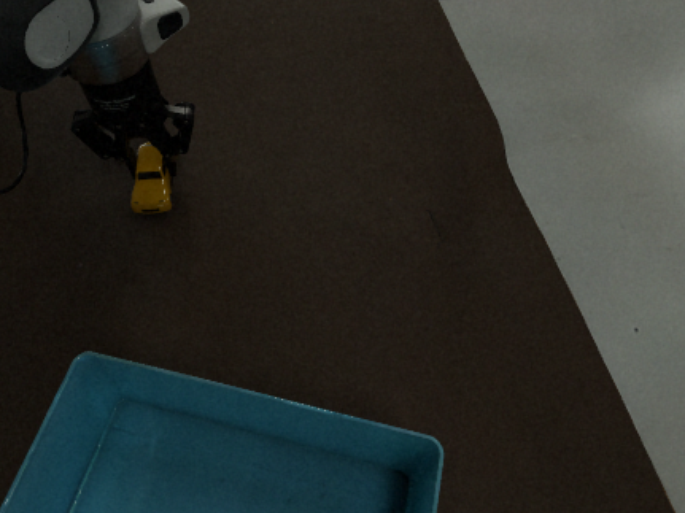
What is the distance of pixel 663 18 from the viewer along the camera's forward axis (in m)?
0.915

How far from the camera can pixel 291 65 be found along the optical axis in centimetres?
83.0

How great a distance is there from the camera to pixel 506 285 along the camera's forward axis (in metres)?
0.646

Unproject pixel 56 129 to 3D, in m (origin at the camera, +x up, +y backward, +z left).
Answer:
(0.178, -0.750, 0.401)

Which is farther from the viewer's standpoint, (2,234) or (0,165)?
(0,165)

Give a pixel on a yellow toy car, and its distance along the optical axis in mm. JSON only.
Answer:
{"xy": [143, 197], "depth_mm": 651}

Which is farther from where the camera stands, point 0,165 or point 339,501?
point 0,165

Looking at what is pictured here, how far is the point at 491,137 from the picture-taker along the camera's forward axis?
74.9 cm

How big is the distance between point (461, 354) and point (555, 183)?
0.904ft

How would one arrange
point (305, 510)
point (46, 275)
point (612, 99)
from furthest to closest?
point (612, 99) > point (46, 275) > point (305, 510)

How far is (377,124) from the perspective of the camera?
771 mm

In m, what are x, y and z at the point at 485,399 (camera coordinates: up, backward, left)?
(-0.144, -0.575, -0.141)

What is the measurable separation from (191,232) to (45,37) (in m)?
0.306

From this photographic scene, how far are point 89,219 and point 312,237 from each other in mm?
278

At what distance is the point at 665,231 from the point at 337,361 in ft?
1.395

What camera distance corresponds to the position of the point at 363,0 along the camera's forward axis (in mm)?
912

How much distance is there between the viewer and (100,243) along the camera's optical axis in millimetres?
654

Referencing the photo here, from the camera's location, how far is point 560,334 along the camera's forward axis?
61.6cm
